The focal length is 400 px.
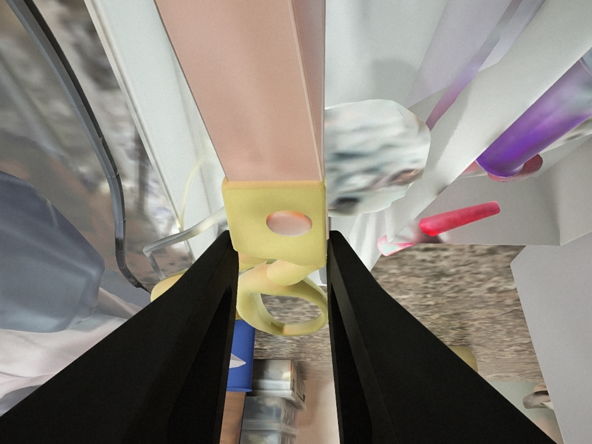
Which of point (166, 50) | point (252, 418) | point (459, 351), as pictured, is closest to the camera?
point (166, 50)

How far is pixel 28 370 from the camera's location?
0.198 metres

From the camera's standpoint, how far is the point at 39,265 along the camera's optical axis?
0.500 ft

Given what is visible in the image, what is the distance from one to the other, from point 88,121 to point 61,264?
7.6cm

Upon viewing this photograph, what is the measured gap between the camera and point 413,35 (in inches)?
4.14

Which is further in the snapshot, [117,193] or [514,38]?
[117,193]

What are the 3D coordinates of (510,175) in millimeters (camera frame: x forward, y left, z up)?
(102, -55, 12)

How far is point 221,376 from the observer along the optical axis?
3.84 inches

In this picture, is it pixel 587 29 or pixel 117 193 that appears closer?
pixel 587 29

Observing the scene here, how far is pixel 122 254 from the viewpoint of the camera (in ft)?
0.670

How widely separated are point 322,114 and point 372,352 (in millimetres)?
40

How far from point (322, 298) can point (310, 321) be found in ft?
0.147

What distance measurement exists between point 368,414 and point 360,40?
0.095 meters

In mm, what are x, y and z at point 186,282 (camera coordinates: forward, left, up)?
(82, 23, -13)

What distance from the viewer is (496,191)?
150mm

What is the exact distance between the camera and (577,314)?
6.64 inches

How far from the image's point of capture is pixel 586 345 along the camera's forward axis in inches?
6.47
